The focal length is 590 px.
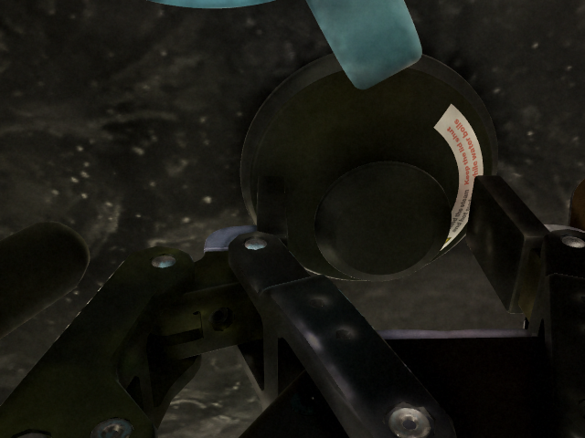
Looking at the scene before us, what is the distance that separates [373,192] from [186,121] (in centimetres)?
7.0

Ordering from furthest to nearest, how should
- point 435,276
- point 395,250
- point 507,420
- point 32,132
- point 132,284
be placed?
1. point 435,276
2. point 32,132
3. point 395,250
4. point 132,284
5. point 507,420

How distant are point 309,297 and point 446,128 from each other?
0.094 m

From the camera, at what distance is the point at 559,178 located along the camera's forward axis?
204mm

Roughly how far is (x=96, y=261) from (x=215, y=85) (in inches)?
3.23

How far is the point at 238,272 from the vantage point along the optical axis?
4.63 inches

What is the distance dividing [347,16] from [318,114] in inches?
2.87

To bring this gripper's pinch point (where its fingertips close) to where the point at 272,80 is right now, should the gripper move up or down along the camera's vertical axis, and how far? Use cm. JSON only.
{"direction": "up", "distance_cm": 3.8}

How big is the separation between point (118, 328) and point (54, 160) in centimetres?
11.7

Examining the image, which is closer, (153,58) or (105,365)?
(105,365)

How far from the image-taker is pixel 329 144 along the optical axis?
0.174 m

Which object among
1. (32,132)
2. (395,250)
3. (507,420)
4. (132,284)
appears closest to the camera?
(507,420)

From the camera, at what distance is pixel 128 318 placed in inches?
3.94

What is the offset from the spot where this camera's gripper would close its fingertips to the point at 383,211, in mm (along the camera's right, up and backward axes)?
(0, -3, 14)

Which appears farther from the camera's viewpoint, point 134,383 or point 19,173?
point 19,173

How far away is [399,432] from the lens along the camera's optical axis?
73 mm

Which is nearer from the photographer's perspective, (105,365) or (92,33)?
(105,365)

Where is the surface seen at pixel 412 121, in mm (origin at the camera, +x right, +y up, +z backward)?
(35, 28, -171)

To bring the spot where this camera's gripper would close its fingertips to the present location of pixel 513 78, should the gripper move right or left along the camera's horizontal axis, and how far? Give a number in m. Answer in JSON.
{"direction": "right", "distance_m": 0.045}

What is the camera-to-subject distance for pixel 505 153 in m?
0.199

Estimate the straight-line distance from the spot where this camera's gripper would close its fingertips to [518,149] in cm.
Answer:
6.0

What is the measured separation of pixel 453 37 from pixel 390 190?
57 mm

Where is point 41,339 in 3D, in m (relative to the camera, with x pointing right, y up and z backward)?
(-0.101, -0.049, -0.237)

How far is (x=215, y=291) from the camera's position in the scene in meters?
0.118

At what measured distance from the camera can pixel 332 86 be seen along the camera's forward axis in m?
0.168

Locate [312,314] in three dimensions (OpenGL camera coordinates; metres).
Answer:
(0.003, -0.015, -0.094)

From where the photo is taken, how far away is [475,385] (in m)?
0.090
